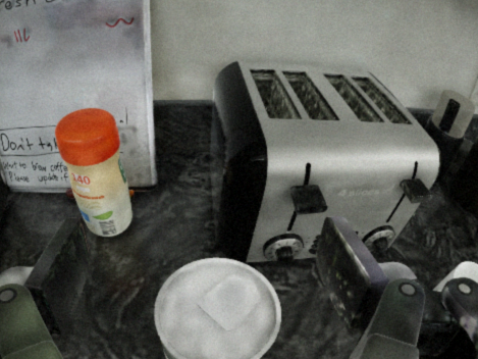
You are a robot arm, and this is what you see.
In this image, is the creamer bottle at pixel (x=111, y=215) less than 70 cm from the tips of the fingers? (yes/no) Yes.
how much do we translate the arm in the plane at right angles to the fingers to target point (x=219, y=245)
Measure in centimeters. 3.0 cm right / 18.3 cm down.
What lateral offset separates the silver toaster at pixel (x=262, y=115) from the gripper's fingertips? Measure in centimeters. 6.9 cm right.
What forward distance along the tool axis separates the fingertips from the silver toaster at pixel (x=262, y=115)? Measure in centimeters. 21.4 cm.
What lateral offset do the fingertips have to make up to be aligned with point (x=382, y=202)? Measure in centimeters. 21.6 cm right.
